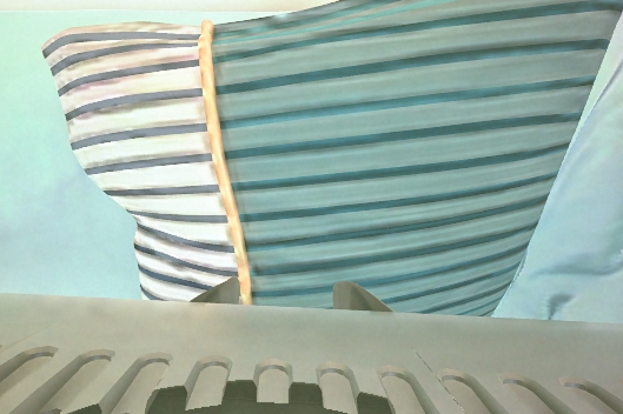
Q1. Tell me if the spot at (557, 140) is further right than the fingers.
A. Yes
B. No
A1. A. Yes

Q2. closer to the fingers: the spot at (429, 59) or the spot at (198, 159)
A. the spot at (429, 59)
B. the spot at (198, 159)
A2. B. the spot at (198, 159)

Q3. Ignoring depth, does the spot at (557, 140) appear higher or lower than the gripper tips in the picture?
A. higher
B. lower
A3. A. higher

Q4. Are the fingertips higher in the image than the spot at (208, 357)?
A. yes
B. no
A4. A. yes

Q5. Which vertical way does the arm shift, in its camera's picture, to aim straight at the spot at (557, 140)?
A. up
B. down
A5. A. up

